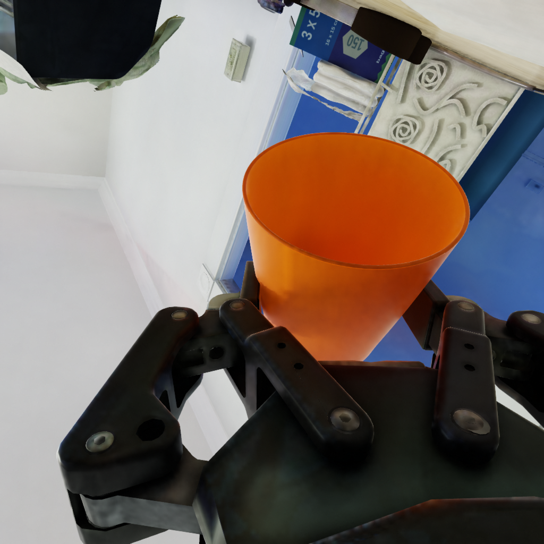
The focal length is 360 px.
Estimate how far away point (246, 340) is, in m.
0.101
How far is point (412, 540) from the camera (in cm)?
3.7
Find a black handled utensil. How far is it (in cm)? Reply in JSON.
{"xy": [373, 28], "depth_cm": 38.8}
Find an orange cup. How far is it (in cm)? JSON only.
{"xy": [328, 196], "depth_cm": 16.7}
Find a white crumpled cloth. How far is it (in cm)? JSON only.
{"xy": [310, 84], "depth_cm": 66.6}
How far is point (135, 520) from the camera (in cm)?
7.4
